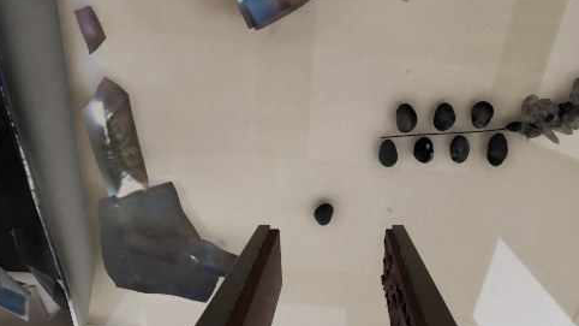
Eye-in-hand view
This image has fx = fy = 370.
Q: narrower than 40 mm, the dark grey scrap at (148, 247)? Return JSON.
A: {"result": false}
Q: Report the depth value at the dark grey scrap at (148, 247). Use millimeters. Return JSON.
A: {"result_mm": 257}
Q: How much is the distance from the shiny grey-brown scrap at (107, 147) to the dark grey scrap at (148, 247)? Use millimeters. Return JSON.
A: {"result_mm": 73}
